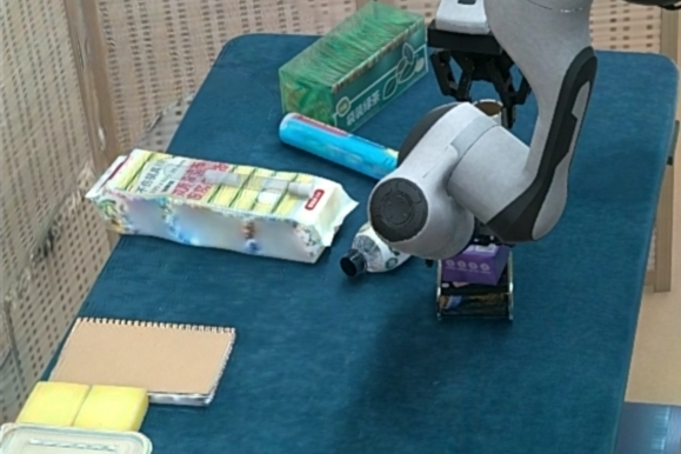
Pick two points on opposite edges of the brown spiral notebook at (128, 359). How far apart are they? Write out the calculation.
Actual size ≈ 21.1 cm
Edges: (60, 354), (224, 367)
Apparent size = sqrt((224 - 60)^2 + (367 - 354)^2) = 165 px
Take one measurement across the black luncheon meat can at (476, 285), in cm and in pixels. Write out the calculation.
Actual size ≈ 9.4 cm
Edges: (437, 285), (512, 285)
Apparent size = 512 - 437 = 75 px
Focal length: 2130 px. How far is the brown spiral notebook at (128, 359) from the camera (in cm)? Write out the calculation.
Distance = focal length * actual size / apparent size = 2130 * 21.1 / 165 = 272.4 cm
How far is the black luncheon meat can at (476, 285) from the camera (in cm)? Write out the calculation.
Distance = focal length * actual size / apparent size = 2130 * 9.4 / 75 = 267.0 cm
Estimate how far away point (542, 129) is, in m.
2.23
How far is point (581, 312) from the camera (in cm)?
267.1
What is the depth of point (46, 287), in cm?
351.2
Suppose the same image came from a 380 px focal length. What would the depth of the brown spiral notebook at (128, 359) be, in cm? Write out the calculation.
Distance = focal length * actual size / apparent size = 380 * 21.1 / 165 = 48.6 cm
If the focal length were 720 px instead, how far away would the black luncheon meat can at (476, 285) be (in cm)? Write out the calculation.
Distance = focal length * actual size / apparent size = 720 * 9.4 / 75 = 90.2 cm
